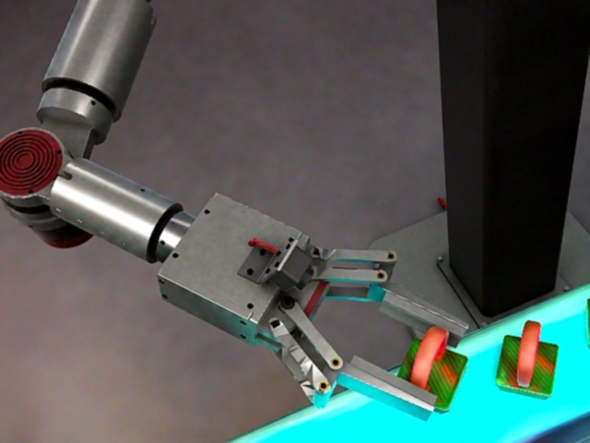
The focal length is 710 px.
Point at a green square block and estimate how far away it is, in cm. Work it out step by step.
Pixel: (440, 375)
Endpoints: (405, 355), (461, 379)
Span in the image = sqrt((461 - 405)^2 + (379 - 355)^2) = 61 px
Real span ≈ 4.2 cm
Distance = focal length * real span / span in the image = 710 * 4.2 / 61 = 48.9 cm
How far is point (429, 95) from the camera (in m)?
1.886
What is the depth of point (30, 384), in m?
1.540
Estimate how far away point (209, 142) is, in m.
1.933
